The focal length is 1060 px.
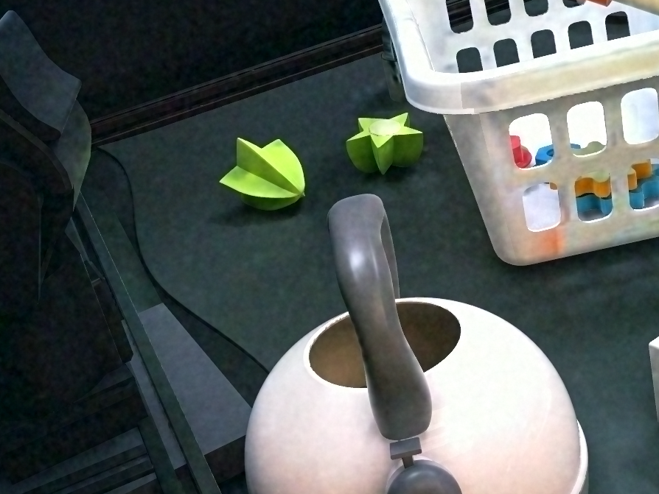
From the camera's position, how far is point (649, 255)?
1.677ft

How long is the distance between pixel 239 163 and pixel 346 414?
1.143 ft

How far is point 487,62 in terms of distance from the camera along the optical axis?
2.313 feet

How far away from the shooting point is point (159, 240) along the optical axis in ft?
2.169

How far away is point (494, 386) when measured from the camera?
343 millimetres

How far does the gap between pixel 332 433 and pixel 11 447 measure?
0.512 ft

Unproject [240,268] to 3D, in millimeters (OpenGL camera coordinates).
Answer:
(-51, -12, -602)

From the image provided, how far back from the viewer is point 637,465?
15.10 inches

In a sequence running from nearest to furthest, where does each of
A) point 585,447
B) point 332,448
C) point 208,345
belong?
1. point 332,448
2. point 585,447
3. point 208,345

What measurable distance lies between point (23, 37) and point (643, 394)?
0.281m

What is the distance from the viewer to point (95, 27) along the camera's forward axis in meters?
0.846

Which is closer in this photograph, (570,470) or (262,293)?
(570,470)

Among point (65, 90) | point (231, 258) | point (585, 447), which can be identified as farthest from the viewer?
point (231, 258)

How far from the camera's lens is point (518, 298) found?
0.504 m

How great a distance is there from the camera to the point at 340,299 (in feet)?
1.783

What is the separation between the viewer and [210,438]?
43.2cm

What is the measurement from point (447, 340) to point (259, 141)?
0.385 metres

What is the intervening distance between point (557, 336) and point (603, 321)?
0.022 meters

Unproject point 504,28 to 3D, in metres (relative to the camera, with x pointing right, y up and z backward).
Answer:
(0.116, 0.145, -0.698)

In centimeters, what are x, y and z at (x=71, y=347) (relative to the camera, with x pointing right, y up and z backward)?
(-10.5, -4.1, -43.2)

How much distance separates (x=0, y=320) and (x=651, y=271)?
29.3 cm

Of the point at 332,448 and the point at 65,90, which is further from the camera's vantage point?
the point at 65,90

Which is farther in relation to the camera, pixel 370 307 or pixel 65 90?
pixel 65 90
